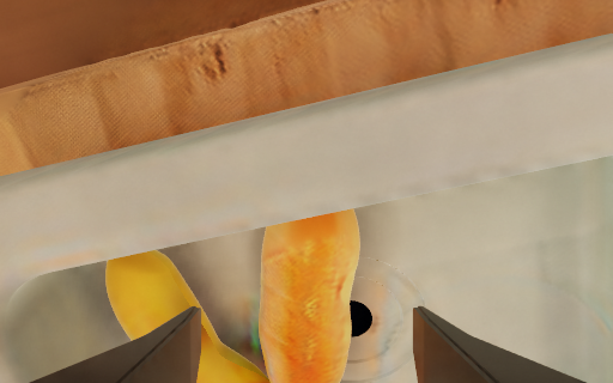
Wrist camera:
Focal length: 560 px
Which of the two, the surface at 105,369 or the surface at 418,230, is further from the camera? surface at 418,230
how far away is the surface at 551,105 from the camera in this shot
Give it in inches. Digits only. 5.2
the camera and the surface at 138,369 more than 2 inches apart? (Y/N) Y
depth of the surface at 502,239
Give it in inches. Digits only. 8.4
